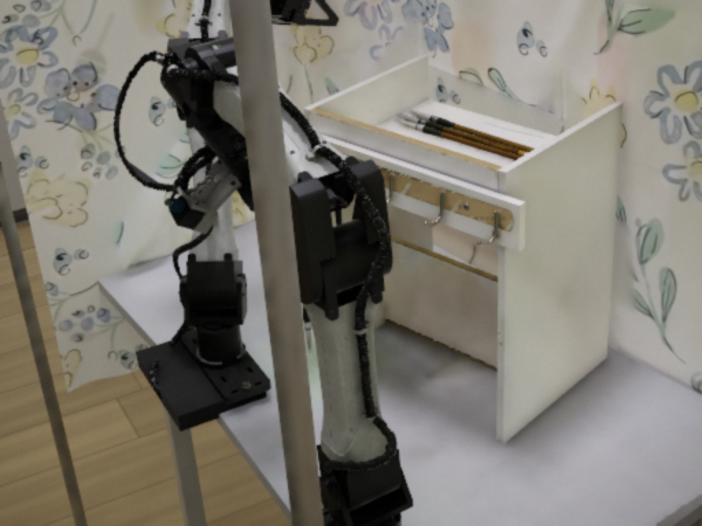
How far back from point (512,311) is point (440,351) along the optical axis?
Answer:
about 0.9 feet
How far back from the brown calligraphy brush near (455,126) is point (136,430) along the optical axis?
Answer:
about 4.0 feet
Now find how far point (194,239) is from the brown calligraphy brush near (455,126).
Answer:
about 1.3 feet
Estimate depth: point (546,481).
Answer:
about 4.7 feet
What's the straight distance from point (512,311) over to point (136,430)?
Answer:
about 5.2 feet
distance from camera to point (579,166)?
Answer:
about 4.6 feet
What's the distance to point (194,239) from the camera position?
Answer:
about 5.3 feet
